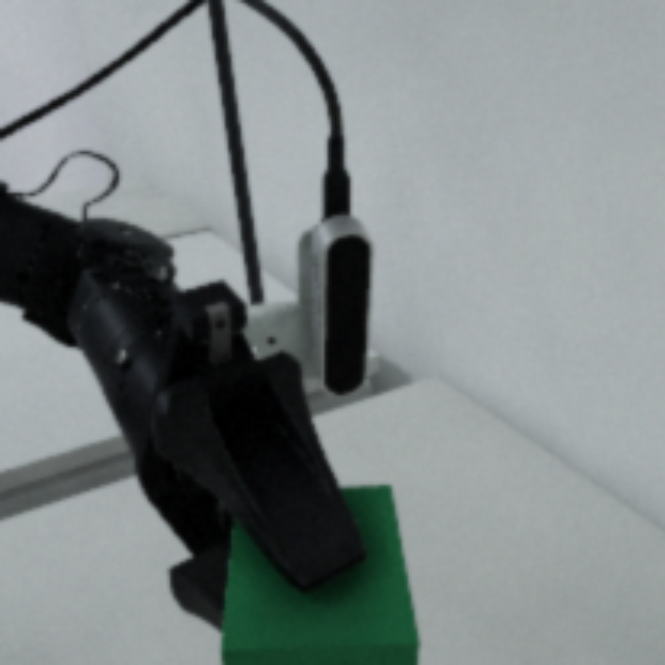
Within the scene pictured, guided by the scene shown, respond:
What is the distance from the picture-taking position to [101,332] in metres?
0.293

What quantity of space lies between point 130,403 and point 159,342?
0.027 m

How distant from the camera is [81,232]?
0.328 meters

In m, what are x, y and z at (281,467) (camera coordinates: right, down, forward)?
(-0.017, 0.039, 0.213)

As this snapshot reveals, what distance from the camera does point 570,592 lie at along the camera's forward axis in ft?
1.827

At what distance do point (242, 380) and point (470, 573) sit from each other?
16.71 inches

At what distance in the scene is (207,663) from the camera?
53.0 centimetres

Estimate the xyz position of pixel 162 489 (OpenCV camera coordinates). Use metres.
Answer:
(-0.066, 0.055, 0.256)

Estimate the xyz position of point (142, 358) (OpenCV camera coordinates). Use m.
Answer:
(-0.080, 0.007, 0.268)

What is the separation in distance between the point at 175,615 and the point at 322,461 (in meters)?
0.424

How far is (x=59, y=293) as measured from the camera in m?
0.339

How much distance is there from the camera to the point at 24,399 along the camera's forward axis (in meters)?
0.943

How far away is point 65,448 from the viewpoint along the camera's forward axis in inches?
32.03

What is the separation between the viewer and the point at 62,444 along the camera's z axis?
821 mm

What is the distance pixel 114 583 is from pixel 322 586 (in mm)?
485

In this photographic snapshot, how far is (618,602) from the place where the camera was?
545 mm

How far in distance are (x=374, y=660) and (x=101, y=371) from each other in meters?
0.168
